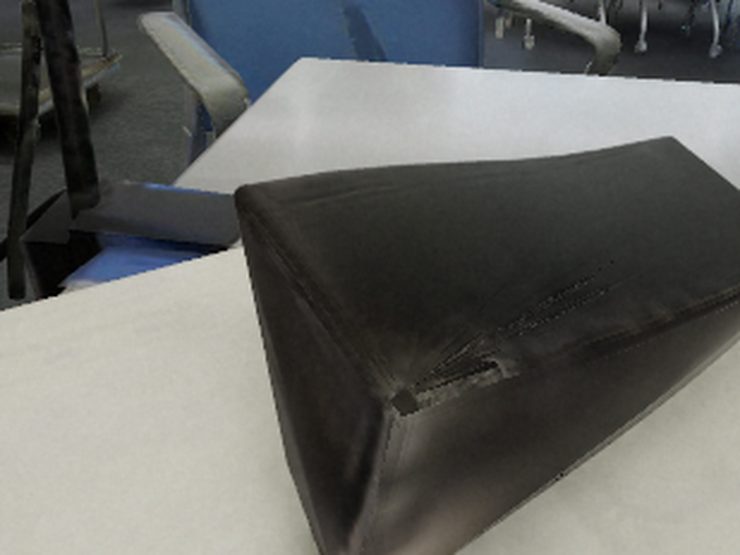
Operator: Would the black box at (422, 314) be more than 200 millimetres from the camera in this shot?
Robot: no
Operator: Estimate the camera's range to the surface at (688, 118). In millimeters, please.
Robot: 342
Operator: what is distance between the surface at (688, 118) and the surface at (92, 493)
In millimeters, please.
Robot: 318
Operator: Okay, the surface at (92, 493) versus the surface at (504, 491): which one's closer to the camera?
Robot: surface at (504, 491)
Operator: Of the surface at (156, 383) and the surface at (609, 493), which lies nearer to the camera?
Robot: surface at (609, 493)
Operator: How far do you reckon the surface at (552, 395) is from the black box at (422, 314)? In millimeters, please.
Robot: 25
Operator: Please compare the surface at (552, 395) and the surface at (221, 424) and say which is nearer to the camera.
Robot: surface at (552, 395)
Operator: What distance is there between the surface at (221, 424) and the surface at (156, 383)? In millimeters, please.
Robot: 22
